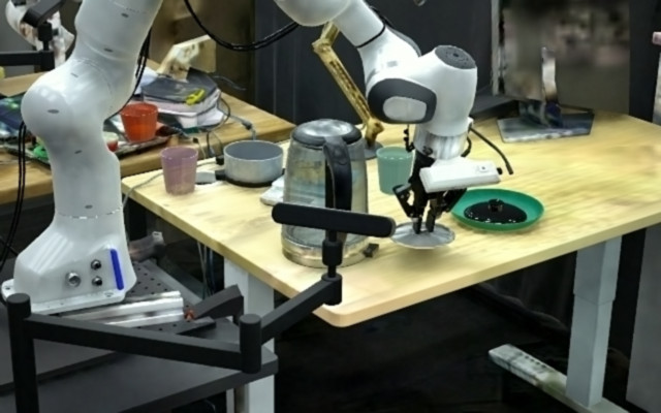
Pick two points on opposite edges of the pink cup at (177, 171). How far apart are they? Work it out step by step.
Actual span: about 6.4 cm
Edges: (163, 171), (195, 171)
Apparent span = 195 - 163 = 32 px
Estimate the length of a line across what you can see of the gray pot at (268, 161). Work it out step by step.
Actual span: about 11.9 cm
Edges: (224, 164), (282, 164)
Apparent span = 282 - 224 = 58 px
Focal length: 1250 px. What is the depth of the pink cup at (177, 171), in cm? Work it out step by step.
Distance = focal length * actual span / apparent span = 1250 * 6.4 / 32 = 250.0 cm
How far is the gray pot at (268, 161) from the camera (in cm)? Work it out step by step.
Distance = focal length * actual span / apparent span = 1250 * 11.9 / 58 = 256.5 cm
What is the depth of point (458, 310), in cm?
368.0
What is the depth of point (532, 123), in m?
2.922
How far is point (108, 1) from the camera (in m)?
1.880
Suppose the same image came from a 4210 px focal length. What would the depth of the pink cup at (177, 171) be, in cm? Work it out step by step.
Distance = focal length * actual span / apparent span = 4210 * 6.4 / 32 = 842.0 cm
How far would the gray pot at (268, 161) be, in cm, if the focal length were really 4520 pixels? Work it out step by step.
Distance = focal length * actual span / apparent span = 4520 * 11.9 / 58 = 927.4 cm
